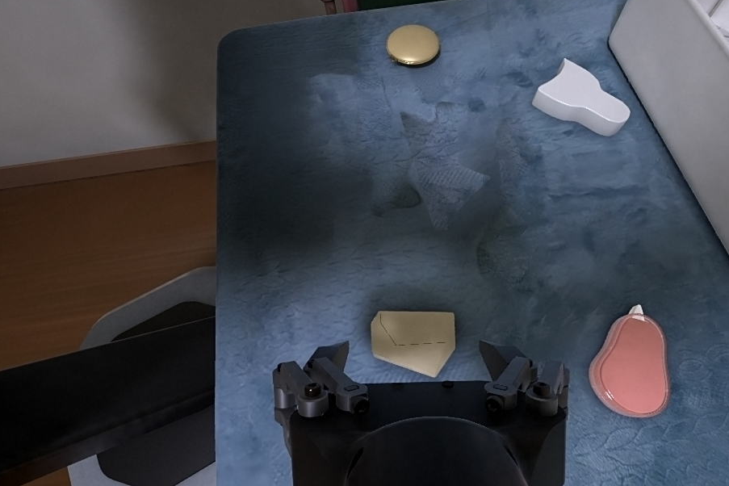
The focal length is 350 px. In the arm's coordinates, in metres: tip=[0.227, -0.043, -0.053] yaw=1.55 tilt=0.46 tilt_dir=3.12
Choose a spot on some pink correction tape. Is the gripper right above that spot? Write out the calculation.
Pink correction tape: at (636, 387)
Going straight down, the gripper lands at: (413, 345)
Gap right in the image: about 0.158 m
Gap up in the image: about -0.029 m
Image right, in the arm's axes = (cos(yaw), sin(yaw)) = (cos(1.55), sin(1.55)) = (0.021, 1.000)
Image up, in the arm's axes = (-sin(yaw), cos(yaw)) = (-1.000, 0.021)
Move = gap right * image right + gap up * image up = 0.158 * (0.021, 1.000) + (-0.029) * (-1.000, 0.021) = (0.032, 0.157) m
Target = tip + move = (0.227, -0.043) + (0.032, 0.157) = (0.259, 0.114) m
Length of the move = sqrt(0.032^2 + 0.157^2) = 0.160 m
Lined up (within 0.02 m)? 0.160 >= 0.02, so no
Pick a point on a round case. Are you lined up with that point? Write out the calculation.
Round case: at (427, 43)
Going straight down, the gripper lands at: (413, 345)
Gap right in the image: about 0.022 m
Gap up in the image: about 0.312 m
Image right, in the arm's axes = (cos(yaw), sin(yaw)) = (cos(1.55), sin(1.55)) = (0.021, 1.000)
Image up, in the arm's axes = (-sin(yaw), cos(yaw)) = (-1.000, 0.021)
Move = gap right * image right + gap up * image up = 0.022 * (0.021, 1.000) + 0.312 * (-1.000, 0.021) = (-0.312, 0.029) m
Target = tip + move = (0.227, -0.043) + (-0.312, 0.029) = (-0.085, -0.014) m
Length of the move = sqrt((-0.312)^2 + 0.029^2) = 0.313 m
Lined up (within 0.02 m)? 0.313 >= 0.02, so no
